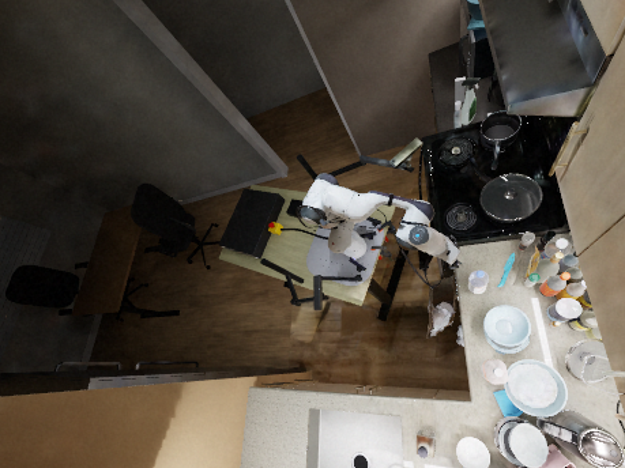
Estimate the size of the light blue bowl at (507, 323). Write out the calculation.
Actual size ~ 18.6 cm
Edges: (507, 305), (507, 345)
Size in pixels = 345 - 305 = 40 px
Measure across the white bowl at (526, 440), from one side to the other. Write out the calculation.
Actual size ~ 13.6 cm
Edges: (513, 453), (544, 438)
Size in pixels = sqrt((544 - 513)**2 + (453 - 438)**2) = 34 px
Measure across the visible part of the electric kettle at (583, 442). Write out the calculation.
Actual size ~ 13.5 cm
Edges: (575, 455), (597, 423)
Size in pixels = sqrt((597 - 575)**2 + (455 - 423)**2) = 39 px
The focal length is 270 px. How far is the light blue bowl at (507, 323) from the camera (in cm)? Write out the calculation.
Depth = focal length * actual size / size in pixels = 270 * 18.6 / 40 = 125.5 cm
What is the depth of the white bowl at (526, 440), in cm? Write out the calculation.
Depth = focal length * actual size / size in pixels = 270 * 13.6 / 34 = 108.0 cm
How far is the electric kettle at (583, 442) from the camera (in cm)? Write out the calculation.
Depth = focal length * actual size / size in pixels = 270 * 13.5 / 39 = 93.5 cm
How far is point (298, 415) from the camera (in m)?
1.550
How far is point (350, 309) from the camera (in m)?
2.528
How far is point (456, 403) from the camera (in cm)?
127.8
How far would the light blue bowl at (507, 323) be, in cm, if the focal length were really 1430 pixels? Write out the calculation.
Depth = focal length * actual size / size in pixels = 1430 * 18.6 / 40 = 665.0 cm
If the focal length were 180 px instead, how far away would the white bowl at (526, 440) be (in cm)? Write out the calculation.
Depth = focal length * actual size / size in pixels = 180 * 13.6 / 34 = 72.0 cm
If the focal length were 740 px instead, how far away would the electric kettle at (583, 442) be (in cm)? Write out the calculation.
Depth = focal length * actual size / size in pixels = 740 * 13.5 / 39 = 256.2 cm
